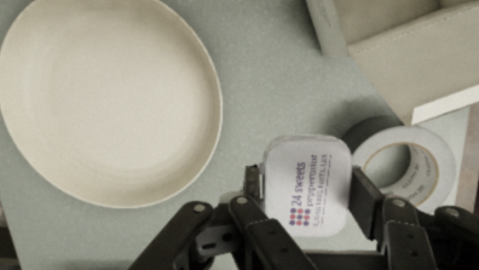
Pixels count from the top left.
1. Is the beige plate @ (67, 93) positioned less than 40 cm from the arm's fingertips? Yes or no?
Yes
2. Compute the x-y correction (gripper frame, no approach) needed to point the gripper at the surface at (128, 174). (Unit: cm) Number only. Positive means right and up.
(-18.9, -7.7)
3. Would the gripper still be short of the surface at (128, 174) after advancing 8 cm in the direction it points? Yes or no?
Yes
